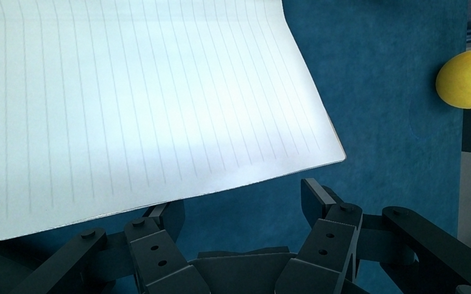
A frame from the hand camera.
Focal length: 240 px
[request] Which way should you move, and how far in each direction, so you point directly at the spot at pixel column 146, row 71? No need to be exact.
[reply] left: 2 inches / up: 3 inches
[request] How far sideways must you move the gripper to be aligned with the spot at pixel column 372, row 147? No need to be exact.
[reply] right: 6 inches
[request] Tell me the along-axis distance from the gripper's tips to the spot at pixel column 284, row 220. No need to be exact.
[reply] 3 inches
